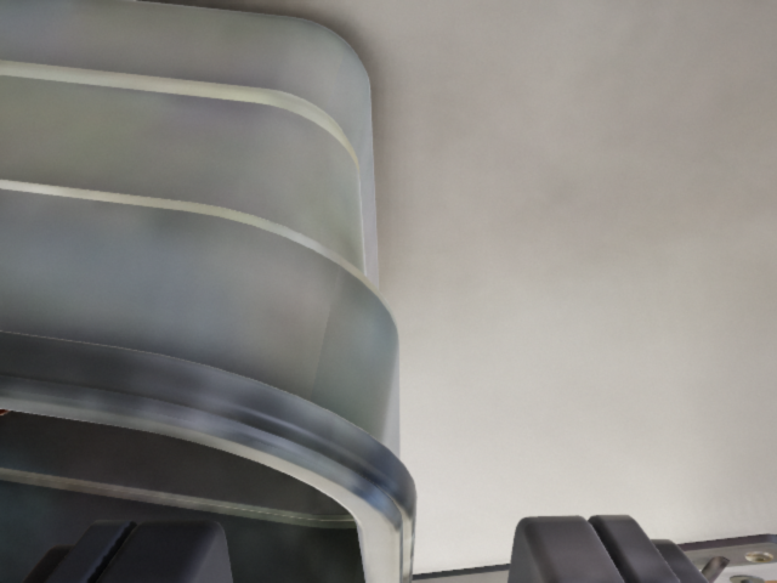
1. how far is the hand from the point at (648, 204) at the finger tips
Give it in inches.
Around 2.7 inches
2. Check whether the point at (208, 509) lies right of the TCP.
Nope
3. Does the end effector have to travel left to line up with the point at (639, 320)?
Nope
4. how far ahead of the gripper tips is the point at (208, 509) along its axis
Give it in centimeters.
Around 3.5 centimeters
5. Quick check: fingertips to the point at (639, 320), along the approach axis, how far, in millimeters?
Around 54 millimeters
